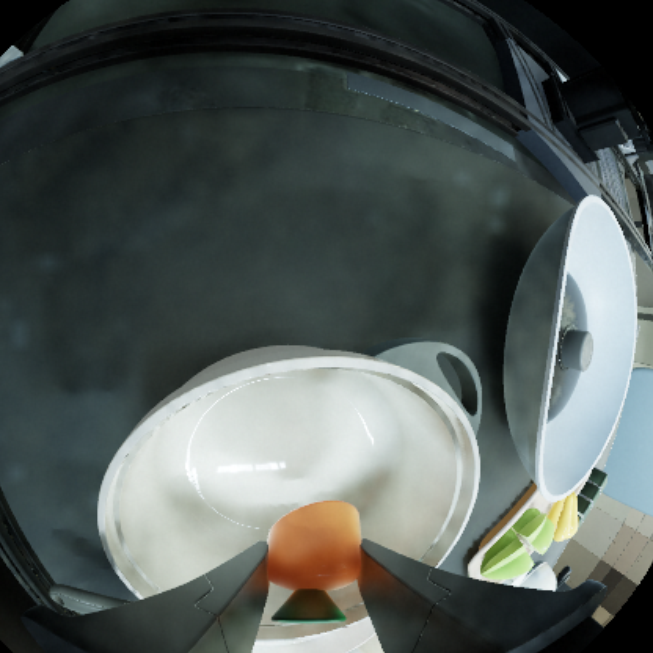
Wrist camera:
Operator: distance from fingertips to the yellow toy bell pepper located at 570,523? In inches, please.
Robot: Something like 12 inches.
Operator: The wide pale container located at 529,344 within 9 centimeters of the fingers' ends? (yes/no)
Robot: no
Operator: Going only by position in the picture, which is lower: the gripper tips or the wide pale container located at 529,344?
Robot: The gripper tips are lower in the picture.
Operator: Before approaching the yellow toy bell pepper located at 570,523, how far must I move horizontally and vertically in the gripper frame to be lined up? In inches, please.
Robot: Shift 11 inches right and 4 inches down.
